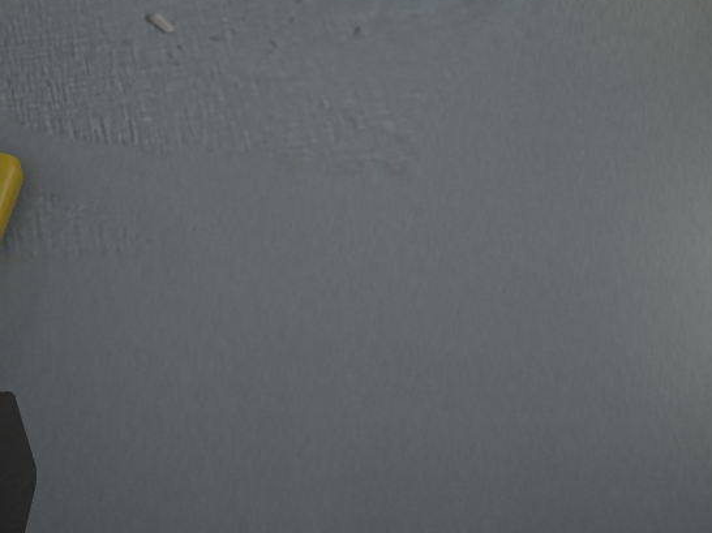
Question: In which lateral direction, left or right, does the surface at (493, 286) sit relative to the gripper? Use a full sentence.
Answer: From the hand's current position, the surface at (493, 286) is to the right.

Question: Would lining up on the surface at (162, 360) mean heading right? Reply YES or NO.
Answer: NO

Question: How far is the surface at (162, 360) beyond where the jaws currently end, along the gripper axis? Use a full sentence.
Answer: The approach-axis offset between the TCP and the surface at (162, 360) is 263mm.

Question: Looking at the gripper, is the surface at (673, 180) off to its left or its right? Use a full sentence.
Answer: The lateral correction needed for the surface at (673, 180) is to the right.

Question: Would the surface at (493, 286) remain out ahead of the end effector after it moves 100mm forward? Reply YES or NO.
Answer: YES

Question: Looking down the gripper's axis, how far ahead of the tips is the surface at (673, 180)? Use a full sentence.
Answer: Ignoring sideways offset, the surface at (673, 180) is ahead of the fingertips along the approach axis by 377mm.

